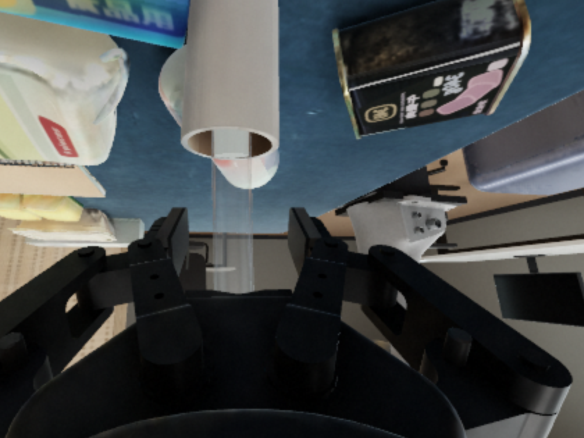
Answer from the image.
Camera-to-paper tube seen at (241, 81) range? In centimetres, please. Roughly is fine.
The distance from the camera to the paper tube seen at (241, 81) comes out to 13 centimetres.
the depth at the black tin box seen at (463, 61)? In centimetres, please. Roughly is fine.
The black tin box seen at (463, 61) lies at roughly 18 centimetres from the camera.
Estimate the camera's range to the spot at (59, 249). In centimetres, please. Roughly is fine.
The spot at (59, 249) sits 84 centimetres from the camera.
Tell me which of the spot at (569, 141) and the spot at (206, 334) sits nearer to the lens.
Of the spot at (206, 334) and the spot at (569, 141), the one nearer the lens is the spot at (206, 334).
